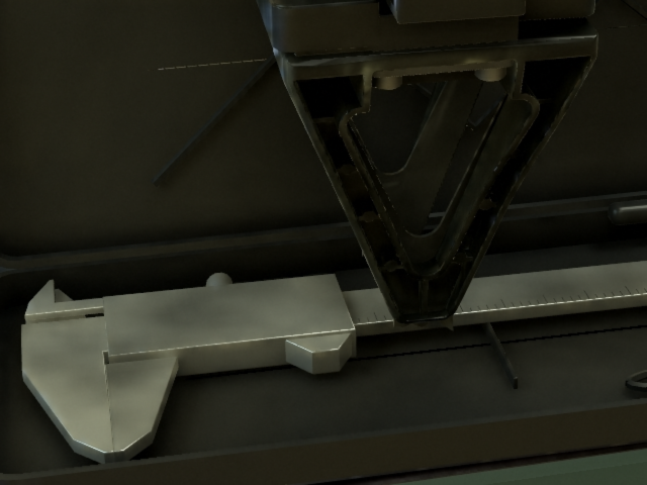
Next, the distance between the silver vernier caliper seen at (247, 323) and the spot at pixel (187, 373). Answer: 1.8 cm
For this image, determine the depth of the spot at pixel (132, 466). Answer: 33.0 cm
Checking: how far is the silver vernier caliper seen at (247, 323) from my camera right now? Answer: 37.9 cm
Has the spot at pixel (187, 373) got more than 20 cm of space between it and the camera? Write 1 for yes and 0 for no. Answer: 1
